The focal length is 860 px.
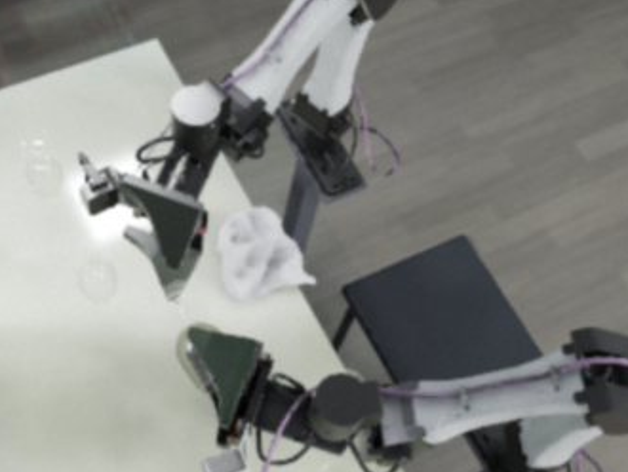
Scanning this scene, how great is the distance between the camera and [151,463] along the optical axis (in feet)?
3.900

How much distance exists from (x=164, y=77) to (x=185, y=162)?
510mm

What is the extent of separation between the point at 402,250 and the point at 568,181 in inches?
21.66

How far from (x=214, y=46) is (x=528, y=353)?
1331 millimetres

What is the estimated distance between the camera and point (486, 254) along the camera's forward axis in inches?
90.86

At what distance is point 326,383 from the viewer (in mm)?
875

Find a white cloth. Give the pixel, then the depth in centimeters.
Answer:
(273, 261), 136.0 centimeters

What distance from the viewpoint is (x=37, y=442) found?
117.9 cm

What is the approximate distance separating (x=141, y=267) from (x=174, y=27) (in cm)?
135.9

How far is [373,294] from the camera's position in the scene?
169.5 cm

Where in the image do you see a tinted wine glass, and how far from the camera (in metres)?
[181, 345], 0.956 metres

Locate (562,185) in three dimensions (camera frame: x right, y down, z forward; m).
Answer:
(0.696, -0.139, 2.452)

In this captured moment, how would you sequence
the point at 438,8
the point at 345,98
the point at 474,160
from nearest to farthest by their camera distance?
the point at 345,98, the point at 474,160, the point at 438,8

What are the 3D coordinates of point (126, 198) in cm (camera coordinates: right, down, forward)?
(-22.4, -4.4, 102.5)

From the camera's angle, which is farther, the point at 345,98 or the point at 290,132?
the point at 290,132

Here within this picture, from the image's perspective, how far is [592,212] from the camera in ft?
7.952

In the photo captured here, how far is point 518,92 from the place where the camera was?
8.498 ft

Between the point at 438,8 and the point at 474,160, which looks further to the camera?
the point at 438,8

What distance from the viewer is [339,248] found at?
225.0cm
